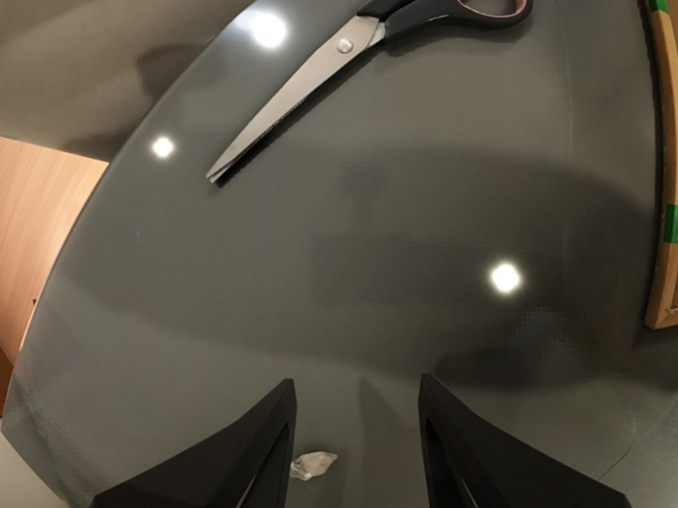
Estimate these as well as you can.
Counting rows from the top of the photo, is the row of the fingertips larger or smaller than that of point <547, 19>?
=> Larger.
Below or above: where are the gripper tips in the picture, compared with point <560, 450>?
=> Above.
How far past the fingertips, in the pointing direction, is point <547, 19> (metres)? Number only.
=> 0.097
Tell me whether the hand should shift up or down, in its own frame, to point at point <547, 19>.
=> up
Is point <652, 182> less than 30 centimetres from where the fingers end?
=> Yes.
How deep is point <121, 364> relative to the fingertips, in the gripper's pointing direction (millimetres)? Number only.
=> 61
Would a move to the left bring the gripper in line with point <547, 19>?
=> No.
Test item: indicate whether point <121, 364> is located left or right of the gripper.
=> left
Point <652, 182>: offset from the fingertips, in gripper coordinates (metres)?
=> 0.187 to the right, 0.062 up and 0.081 forward
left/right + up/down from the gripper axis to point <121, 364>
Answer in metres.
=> 0.163 to the left and 0.059 down
